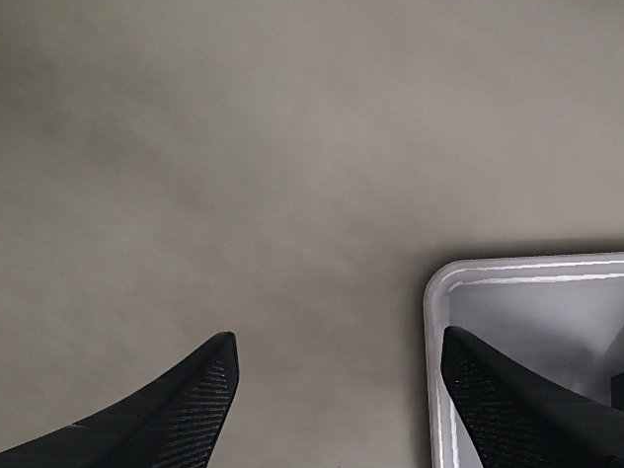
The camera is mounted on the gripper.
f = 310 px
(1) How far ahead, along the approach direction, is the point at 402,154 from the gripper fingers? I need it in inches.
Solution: About 5.9 in.
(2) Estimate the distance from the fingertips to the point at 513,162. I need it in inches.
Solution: My estimate: 8.4 in.
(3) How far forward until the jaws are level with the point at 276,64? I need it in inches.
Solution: Still 7.0 in.
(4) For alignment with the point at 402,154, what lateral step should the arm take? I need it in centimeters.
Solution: Roughly 5.2 cm to the right for the point at 402,154.
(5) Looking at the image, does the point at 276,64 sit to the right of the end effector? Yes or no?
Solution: no
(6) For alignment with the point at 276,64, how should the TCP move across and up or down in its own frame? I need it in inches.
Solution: The in-plane displacement from the gripper axis to the point at 276,64 amounts to 1.8 in to the left and 5.4 in up.
